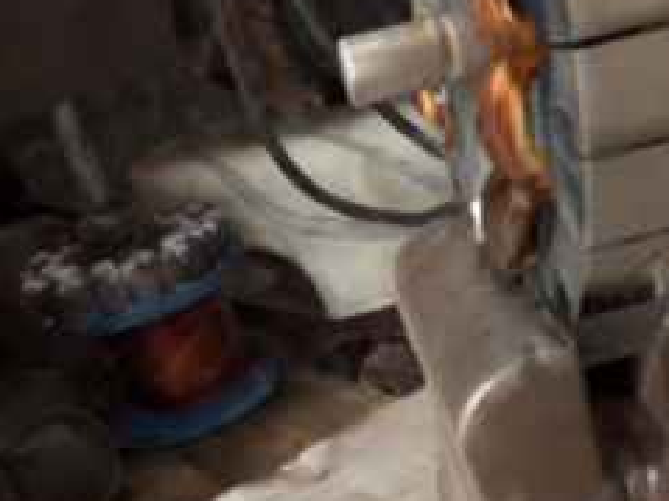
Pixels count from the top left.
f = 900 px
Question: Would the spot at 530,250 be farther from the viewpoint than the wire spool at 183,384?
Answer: No

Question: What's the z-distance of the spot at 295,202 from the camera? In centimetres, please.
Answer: Somewhere near 67 centimetres.

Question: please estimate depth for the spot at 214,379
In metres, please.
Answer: Around 0.66 metres.

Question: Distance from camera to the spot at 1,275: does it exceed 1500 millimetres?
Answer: No

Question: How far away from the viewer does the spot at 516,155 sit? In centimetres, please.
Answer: The depth is 16 centimetres.

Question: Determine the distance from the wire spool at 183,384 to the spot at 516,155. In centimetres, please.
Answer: Looks like 52 centimetres.

